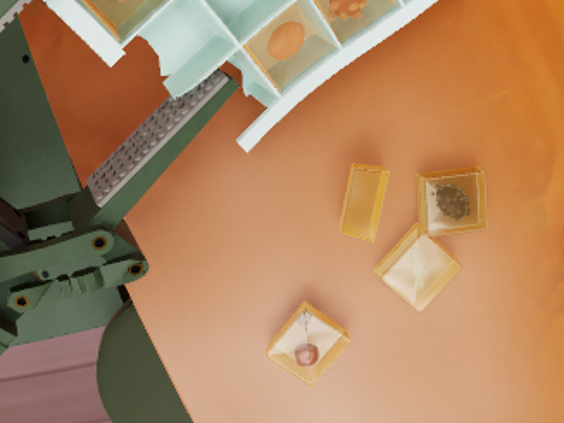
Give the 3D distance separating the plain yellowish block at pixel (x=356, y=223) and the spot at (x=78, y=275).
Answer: 11.6 centimetres
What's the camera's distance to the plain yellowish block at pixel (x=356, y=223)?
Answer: 23.1 centimetres
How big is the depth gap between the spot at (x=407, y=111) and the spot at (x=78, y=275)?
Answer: 5.7 centimetres
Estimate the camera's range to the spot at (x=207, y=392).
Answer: 27.6 centimetres
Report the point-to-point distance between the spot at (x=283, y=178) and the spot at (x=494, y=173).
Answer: 10.5 centimetres
